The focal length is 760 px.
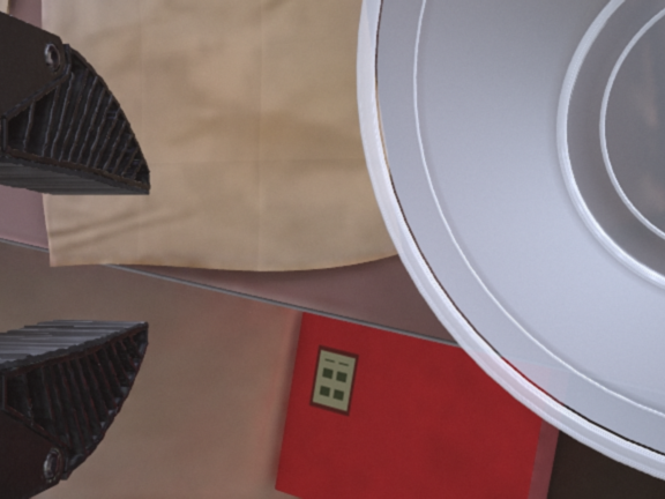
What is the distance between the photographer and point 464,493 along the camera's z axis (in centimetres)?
77.7

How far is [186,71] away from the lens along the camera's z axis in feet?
0.857

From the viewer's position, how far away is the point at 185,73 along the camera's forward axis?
26.2 cm

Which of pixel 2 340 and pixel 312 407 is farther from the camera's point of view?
pixel 312 407

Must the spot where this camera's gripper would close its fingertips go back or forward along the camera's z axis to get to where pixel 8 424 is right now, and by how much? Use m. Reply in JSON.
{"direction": "back", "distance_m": 0.060}

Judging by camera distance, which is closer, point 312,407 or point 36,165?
point 36,165

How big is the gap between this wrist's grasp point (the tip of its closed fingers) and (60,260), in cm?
9.9

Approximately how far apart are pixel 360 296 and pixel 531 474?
0.586 metres

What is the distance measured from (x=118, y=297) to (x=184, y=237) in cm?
35.1

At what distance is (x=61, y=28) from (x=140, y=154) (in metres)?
0.124

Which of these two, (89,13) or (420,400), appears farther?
(420,400)

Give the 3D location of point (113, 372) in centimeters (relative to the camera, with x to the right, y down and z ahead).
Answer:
(-4.9, 2.8, 17.4)

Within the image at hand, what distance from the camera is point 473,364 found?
2.537ft

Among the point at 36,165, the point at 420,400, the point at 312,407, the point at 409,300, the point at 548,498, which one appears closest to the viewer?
the point at 36,165

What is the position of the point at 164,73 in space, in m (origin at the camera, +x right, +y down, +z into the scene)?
(-0.058, -0.061, 0.265)

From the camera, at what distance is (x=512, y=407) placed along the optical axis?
757 millimetres

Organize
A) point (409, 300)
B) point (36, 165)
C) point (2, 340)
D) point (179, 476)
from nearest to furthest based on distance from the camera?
1. point (36, 165)
2. point (2, 340)
3. point (409, 300)
4. point (179, 476)

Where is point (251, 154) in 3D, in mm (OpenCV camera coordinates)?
(-26, -31, 249)

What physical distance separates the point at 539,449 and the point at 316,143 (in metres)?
0.622

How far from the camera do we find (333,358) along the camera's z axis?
840mm

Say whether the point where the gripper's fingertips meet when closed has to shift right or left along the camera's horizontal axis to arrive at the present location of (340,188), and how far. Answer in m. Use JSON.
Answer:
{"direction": "right", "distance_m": 0.061}

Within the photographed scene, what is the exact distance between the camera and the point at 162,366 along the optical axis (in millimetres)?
657

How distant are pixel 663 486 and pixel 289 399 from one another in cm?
44.8

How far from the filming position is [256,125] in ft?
0.813

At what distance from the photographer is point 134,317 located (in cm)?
61.2

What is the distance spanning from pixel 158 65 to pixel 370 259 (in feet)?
0.337

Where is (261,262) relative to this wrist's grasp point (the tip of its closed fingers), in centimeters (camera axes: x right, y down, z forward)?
(3.6, 0.2, 5.1)
